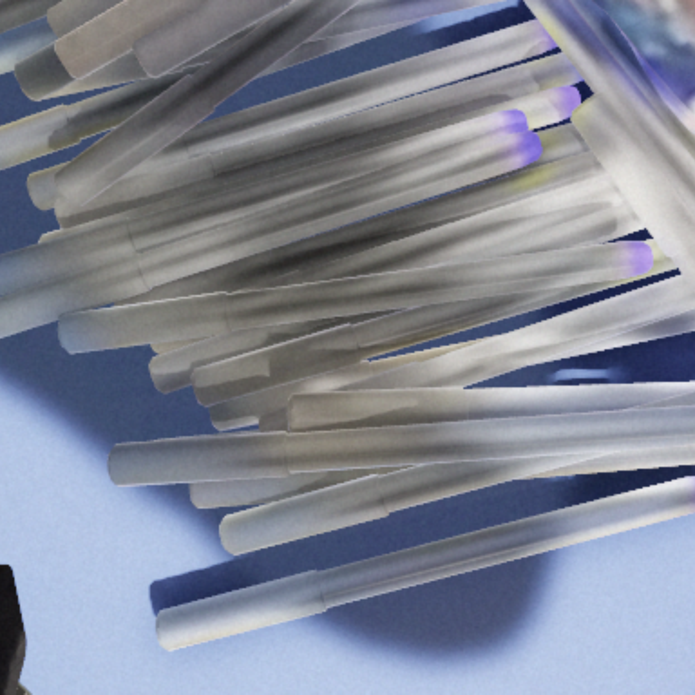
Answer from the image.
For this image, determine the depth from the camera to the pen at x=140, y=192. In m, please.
0.232 m.
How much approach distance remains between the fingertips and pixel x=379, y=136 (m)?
0.148 m.
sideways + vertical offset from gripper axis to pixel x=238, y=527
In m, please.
Left 0.031 m, down 0.061 m.
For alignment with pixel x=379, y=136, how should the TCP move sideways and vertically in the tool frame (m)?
Right 0.004 m, up 0.023 m.
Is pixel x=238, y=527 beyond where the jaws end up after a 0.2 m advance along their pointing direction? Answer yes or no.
No.
